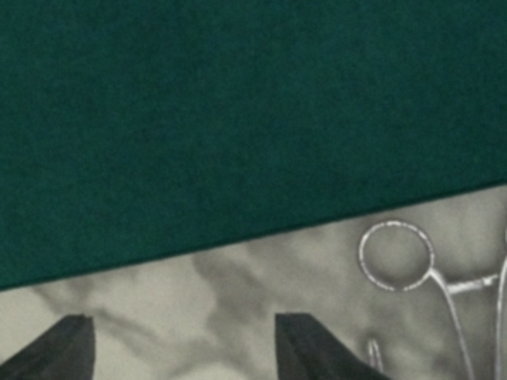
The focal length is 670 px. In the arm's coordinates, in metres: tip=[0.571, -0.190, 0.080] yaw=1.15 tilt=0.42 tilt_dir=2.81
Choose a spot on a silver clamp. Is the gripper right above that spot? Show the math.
Silver clamp: at (435, 275)
Spot straight below the gripper: (200, 196)
Gap right in the picture: about 0.072 m
Gap up in the picture: about -0.026 m
Picture right, in the arm's axes = (cos(yaw), sin(yaw)) = (cos(1.15), sin(1.15)) = (0.408, 0.913)
Picture up, in the arm's axes = (-sin(yaw), cos(yaw)) = (-0.913, 0.408)
Move = gap right * picture right + gap up * picture up = 0.072 * (0.408, 0.913) + (-0.026) * (-0.913, 0.408) = (0.053, 0.055) m
Goal = tip + move = (0.571, -0.190) + (0.053, 0.055) = (0.624, -0.135) m
Length of the move = sqrt(0.053^2 + 0.055^2) = 0.076 m
Lined up (within 0.02 m)? 0.076 >= 0.02, so no
